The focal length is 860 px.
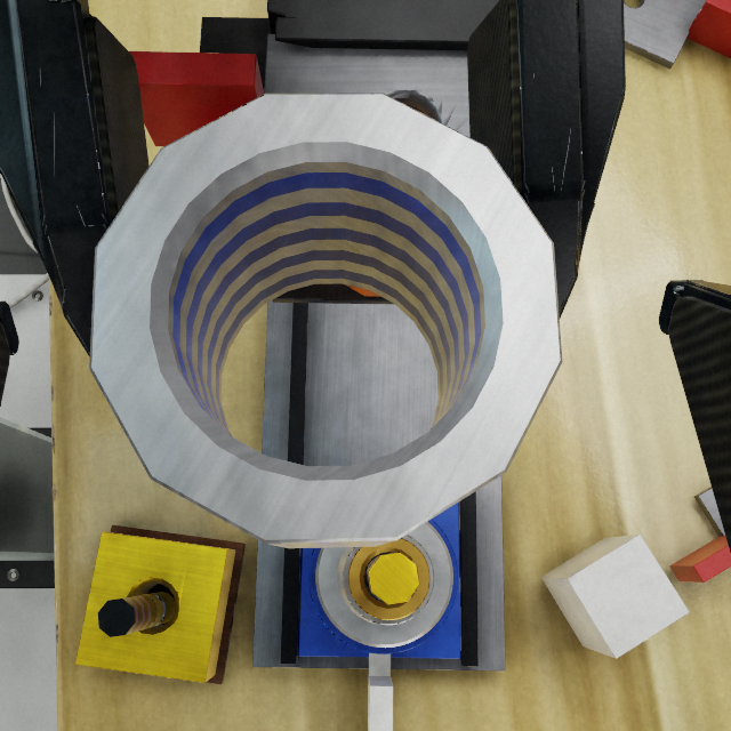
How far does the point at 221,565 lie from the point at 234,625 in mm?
35

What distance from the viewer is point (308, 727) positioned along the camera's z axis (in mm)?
334

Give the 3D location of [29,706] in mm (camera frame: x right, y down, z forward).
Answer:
(-328, 332, 842)

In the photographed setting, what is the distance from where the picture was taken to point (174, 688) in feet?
1.11

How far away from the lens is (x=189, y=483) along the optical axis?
3.19 inches

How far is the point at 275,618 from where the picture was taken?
1.087ft

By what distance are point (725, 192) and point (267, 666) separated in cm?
28.1

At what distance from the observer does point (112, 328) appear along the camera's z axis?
84 mm

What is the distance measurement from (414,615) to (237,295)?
0.473 ft

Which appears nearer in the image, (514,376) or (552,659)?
(514,376)

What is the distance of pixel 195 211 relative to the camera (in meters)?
0.09

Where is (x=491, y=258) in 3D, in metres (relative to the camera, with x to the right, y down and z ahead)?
(0.013, -0.011, 0.087)

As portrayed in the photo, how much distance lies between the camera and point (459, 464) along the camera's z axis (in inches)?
3.23

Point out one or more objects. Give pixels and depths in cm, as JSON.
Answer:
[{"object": "white block", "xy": [620, 601], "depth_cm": 30.2}, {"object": "sleeve", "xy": [243, 239], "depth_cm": 10.2}]

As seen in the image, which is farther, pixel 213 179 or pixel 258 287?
pixel 258 287

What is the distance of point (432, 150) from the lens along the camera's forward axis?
89mm

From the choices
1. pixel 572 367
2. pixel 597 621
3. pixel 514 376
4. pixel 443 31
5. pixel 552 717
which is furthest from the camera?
pixel 572 367

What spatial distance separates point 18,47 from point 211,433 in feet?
0.18
